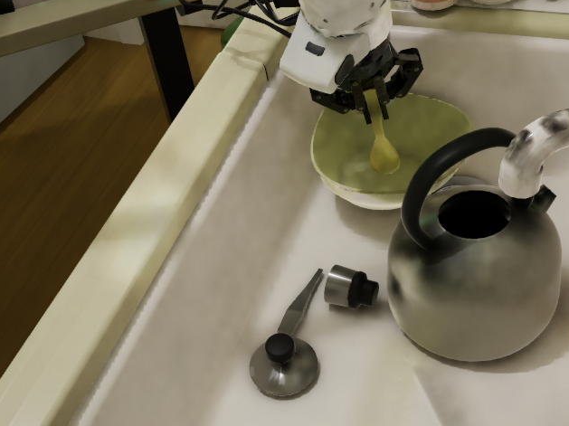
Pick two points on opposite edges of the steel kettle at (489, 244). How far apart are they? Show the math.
Real span ≈ 17.0 cm
Edges: (388, 244), (560, 244)
Apparent span = 560 - 388 = 172 px
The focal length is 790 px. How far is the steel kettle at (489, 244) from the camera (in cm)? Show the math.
Depth = focal length * real span / apparent span = 790 * 17.0 / 172 = 78.1 cm
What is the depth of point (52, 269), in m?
1.987
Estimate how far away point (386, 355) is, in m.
0.837
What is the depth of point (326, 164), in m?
1.000
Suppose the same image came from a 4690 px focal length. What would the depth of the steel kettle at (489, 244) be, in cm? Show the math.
Depth = focal length * real span / apparent span = 4690 * 17.0 / 172 = 463.5 cm
